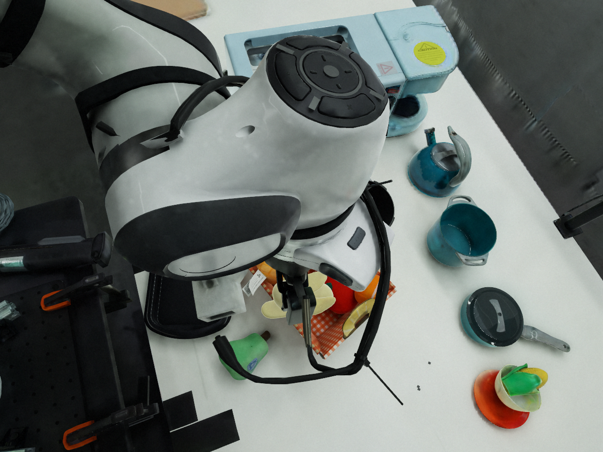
The estimated distance from the teal cooking pot seen at (466, 239) to the teal frying pan seen at (536, 334) is 222 mm.
The distance between the lens and the spot at pixel (50, 400) is 565 mm.
The teal cooking pot seen at (466, 239) has a depth from the camera of 831 mm.
The distance between the lens and the teal frying pan seen at (536, 334) is 737 mm.
The estimated depth of the cookware seen at (487, 322) from the camera is 727 mm.
